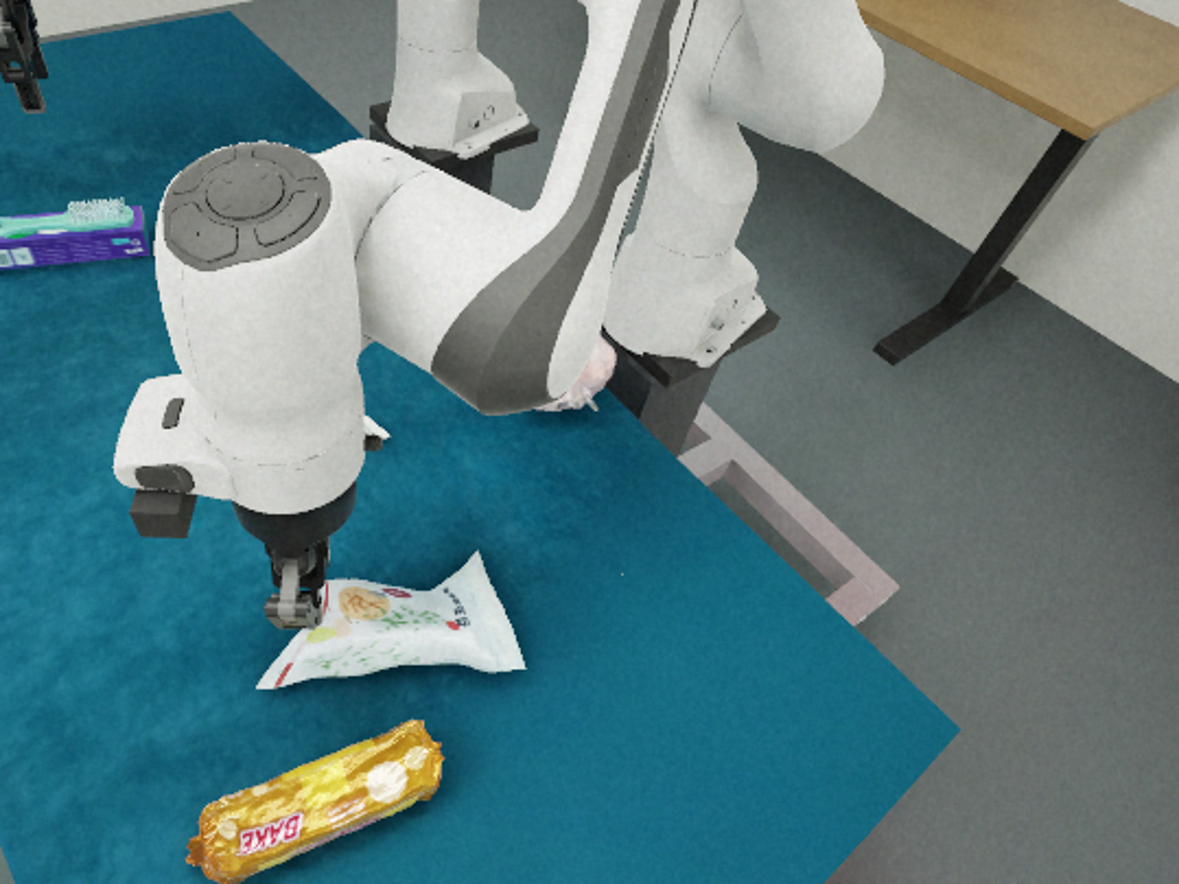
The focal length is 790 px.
The gold snack pack at (x=335, y=810) width?
6 cm
How long would the gold snack pack at (x=335, y=810) be if I held it up to a ruler?
19 cm
